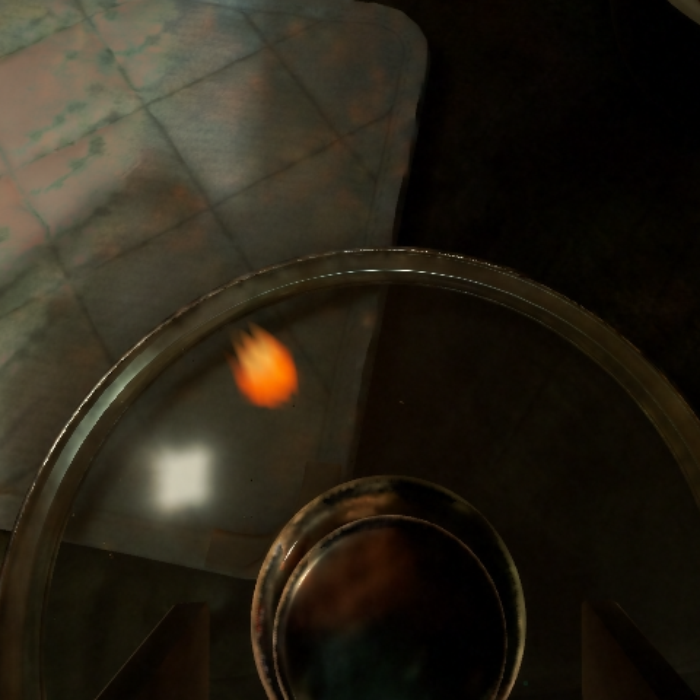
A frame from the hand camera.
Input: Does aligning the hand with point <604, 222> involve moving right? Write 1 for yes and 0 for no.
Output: 1
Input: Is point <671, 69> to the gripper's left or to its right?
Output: I'm going with right.
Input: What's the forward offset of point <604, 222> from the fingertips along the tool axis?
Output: I'd say 8.4 centimeters.
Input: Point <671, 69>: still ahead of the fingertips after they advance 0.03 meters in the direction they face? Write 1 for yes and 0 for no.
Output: 1
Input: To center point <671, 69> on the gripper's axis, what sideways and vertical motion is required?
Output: Move the gripper 7.7 centimeters to the right and 13.5 centimeters up.
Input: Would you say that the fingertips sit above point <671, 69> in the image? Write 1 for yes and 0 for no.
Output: 0.
